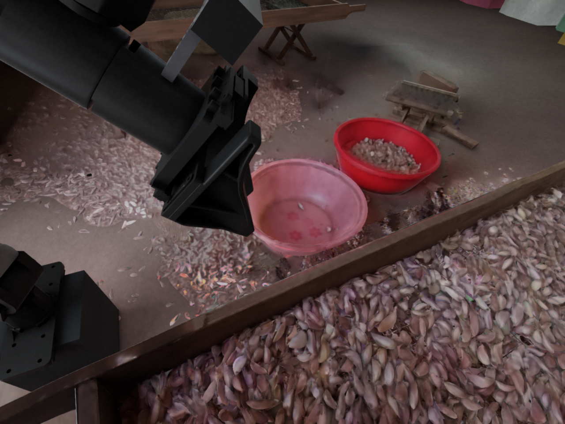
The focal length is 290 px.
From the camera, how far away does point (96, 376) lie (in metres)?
0.291

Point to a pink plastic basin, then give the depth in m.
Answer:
[291,186], 0.974 m

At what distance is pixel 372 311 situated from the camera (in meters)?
0.397

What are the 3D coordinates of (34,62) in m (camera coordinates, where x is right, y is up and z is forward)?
(-0.138, 0.083, 0.159)

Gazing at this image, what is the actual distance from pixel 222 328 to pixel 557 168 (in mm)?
667

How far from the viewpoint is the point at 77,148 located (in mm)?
1120

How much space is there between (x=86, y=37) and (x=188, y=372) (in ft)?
1.106

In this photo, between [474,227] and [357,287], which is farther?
[474,227]

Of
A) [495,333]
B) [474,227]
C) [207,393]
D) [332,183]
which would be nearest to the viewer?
[207,393]

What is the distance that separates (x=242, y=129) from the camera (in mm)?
190

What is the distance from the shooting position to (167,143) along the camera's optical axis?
20.2 centimetres

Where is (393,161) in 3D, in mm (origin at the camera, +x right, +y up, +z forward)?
(416, 190, 1075)

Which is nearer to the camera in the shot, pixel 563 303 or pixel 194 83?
pixel 563 303

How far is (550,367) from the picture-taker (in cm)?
35.6

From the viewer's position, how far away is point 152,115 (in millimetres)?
187

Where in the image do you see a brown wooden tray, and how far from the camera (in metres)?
(259, 307), 0.351 metres

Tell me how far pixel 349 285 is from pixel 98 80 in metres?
0.367

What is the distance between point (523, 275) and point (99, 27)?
57.9cm

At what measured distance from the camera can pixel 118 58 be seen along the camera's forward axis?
0.170 metres
